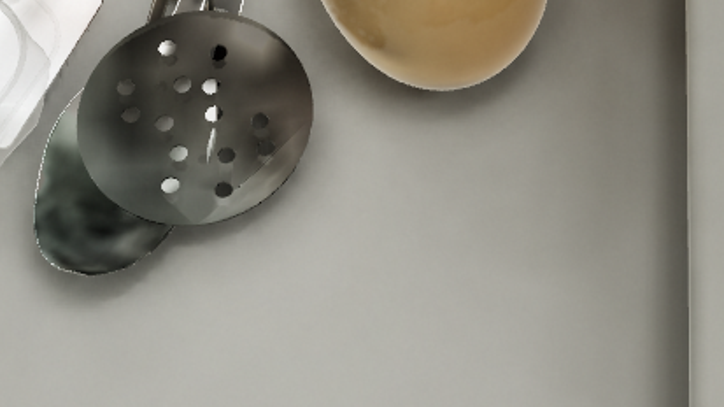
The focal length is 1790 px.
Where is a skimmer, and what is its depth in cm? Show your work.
Location: (135, 186)
Edge pixels: (112, 201), (278, 35)
Size in the image = √((278 - 112)² + (201 - 35)²) = 235 px
True size ≈ 4.7 cm
Distance from the camera = focal length × true size / size in the image = 1790 × 4.7 / 235 = 35.8 cm
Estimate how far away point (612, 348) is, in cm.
31.3
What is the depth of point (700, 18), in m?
0.308
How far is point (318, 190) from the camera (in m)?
0.343
